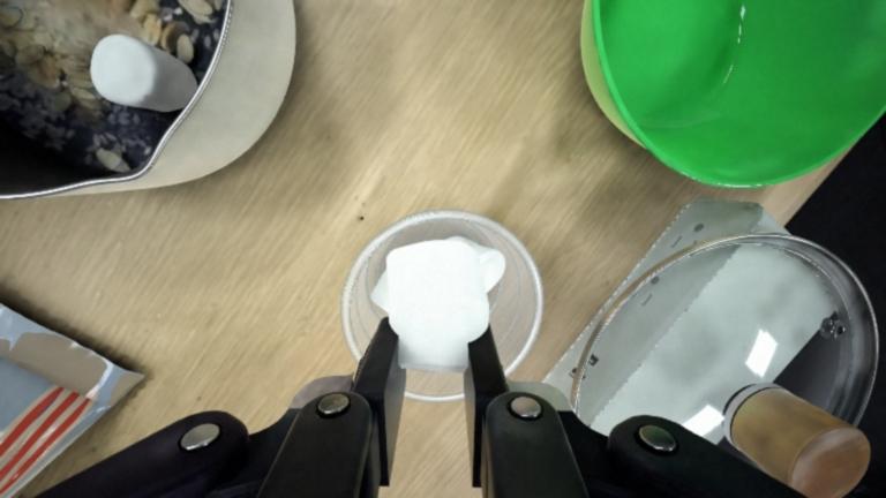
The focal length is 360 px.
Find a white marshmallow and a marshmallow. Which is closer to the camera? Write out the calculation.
White marshmallow: at (425, 280), depth ≈ 9.1 cm
Marshmallow: at (139, 68), depth ≈ 15.0 cm
Compare the depths: 9.1 < 15.0
Answer: white marshmallow
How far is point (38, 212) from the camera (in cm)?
18.9
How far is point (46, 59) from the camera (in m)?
0.171
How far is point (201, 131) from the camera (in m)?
0.133
